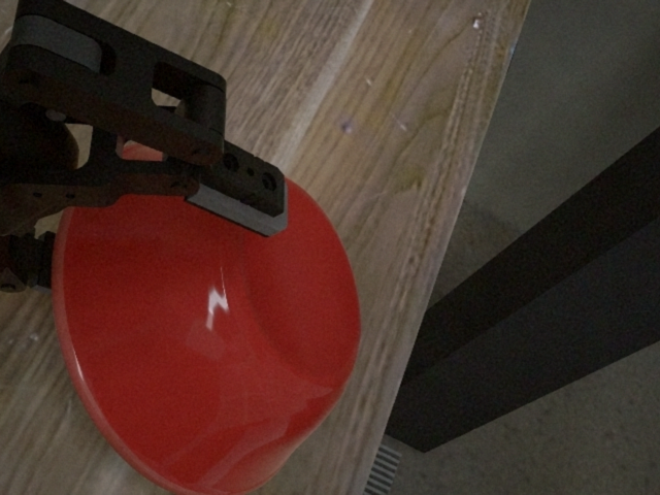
Of the spot at <538, 132> and the spot at <266, 68>, which has the smaller depth? Reply in plain English. Answer: In the comparison between the spot at <538, 132> and the spot at <266, 68>, the closer to the camera is the spot at <266, 68>.
Can you tell how far the spot at <103, 236> is from the camera? I need it in centimetres. Reply in plain English. Answer: The range from the camera to the spot at <103, 236> is 30.5 centimetres.
Camera distance of the spot at <623, 8>? I need it in centimetres. Reply in plain English. Answer: From the lens, the spot at <623, 8> is about 123.0 centimetres away.
How far off is the spot at <230, 398> from whoever took this picture? I need it in centimetres. Reply in plain English. Answer: Looking through the camera, the spot at <230, 398> is about 30.1 centimetres away.
How far into the scene is the spot at <524, 367>, counting from the camera? I need it in centimetres. Reply in plain English. Answer: The camera sees the spot at <524, 367> at a depth of 105.7 centimetres.
Could you check if the spot at <509, 472> is closer to the camera than 200 centimetres? Answer: yep
Measure the spot at <266, 68> to the spot at <623, 8>, straight line. I need it in centimetres. Reply in plain English. Answer: The distance from the spot at <266, 68> to the spot at <623, 8> is 91.5 centimetres.
